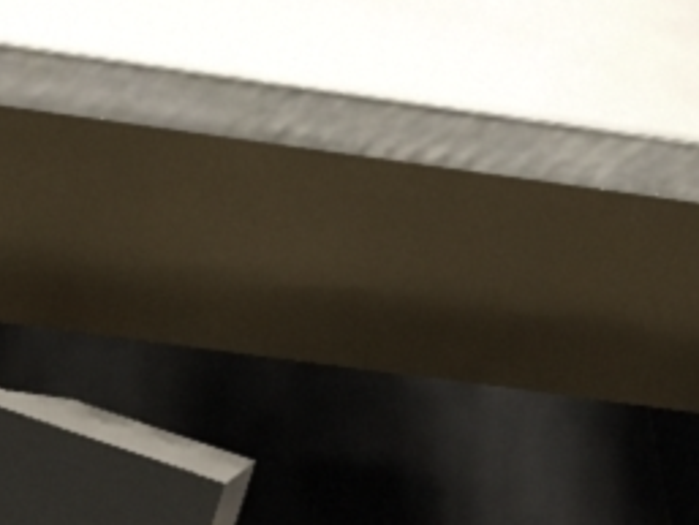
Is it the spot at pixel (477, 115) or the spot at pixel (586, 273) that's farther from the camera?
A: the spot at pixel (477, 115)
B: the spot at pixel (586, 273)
B
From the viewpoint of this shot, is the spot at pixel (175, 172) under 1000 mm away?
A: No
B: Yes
B
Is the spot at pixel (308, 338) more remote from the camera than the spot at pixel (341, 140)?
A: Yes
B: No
A
